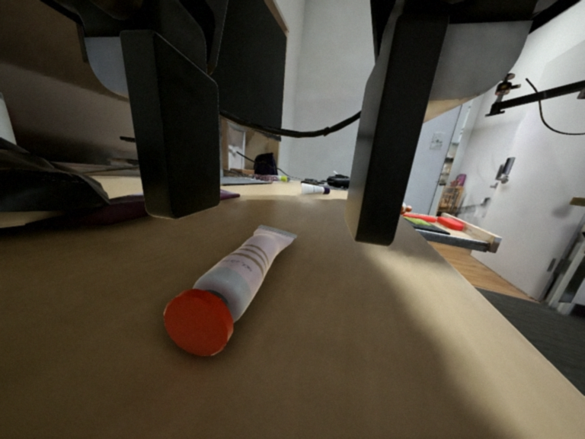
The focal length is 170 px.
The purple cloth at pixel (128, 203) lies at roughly 4.8 inches from the camera.
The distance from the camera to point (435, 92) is 1.1 inches.
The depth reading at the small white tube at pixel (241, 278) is 1.9 inches.
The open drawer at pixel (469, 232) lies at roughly 20.6 inches from the camera.
